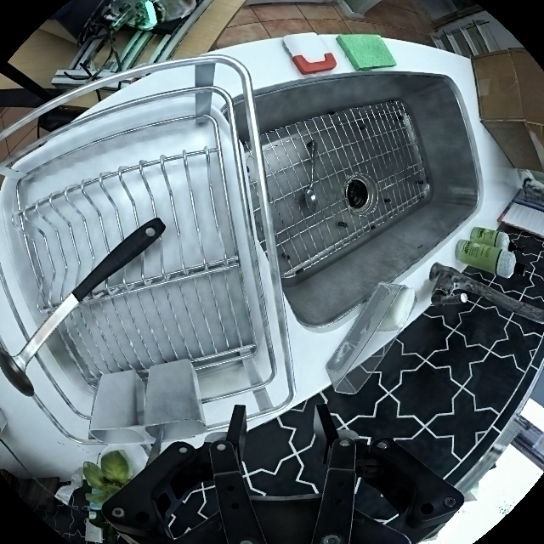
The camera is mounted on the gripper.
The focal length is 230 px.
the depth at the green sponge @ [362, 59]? 263 millimeters.
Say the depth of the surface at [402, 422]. 305 millimeters.
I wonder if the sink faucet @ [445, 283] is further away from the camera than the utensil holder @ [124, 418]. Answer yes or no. Yes.
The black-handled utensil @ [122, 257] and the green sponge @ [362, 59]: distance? 478 millimeters.
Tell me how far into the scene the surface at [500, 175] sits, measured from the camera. 518 millimeters.
